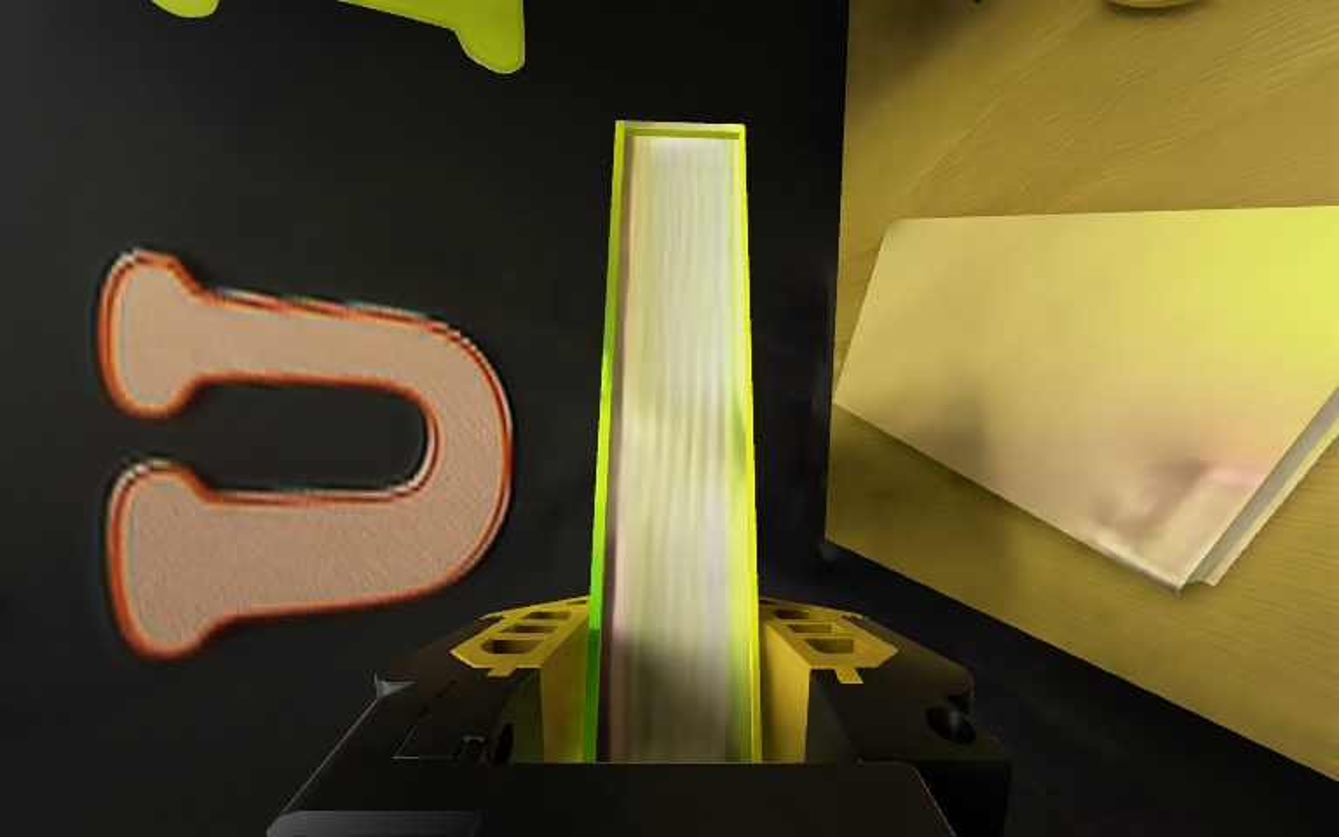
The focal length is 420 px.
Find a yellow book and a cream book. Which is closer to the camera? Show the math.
Yellow book: at (694, 332), depth ≈ 11.2 cm
Cream book: at (1073, 360), depth ≈ 24.4 cm
Compare the depths: 11.2 < 24.4
Closer: yellow book
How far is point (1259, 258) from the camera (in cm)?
18.3
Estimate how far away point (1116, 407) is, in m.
0.226
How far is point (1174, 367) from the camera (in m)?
0.206
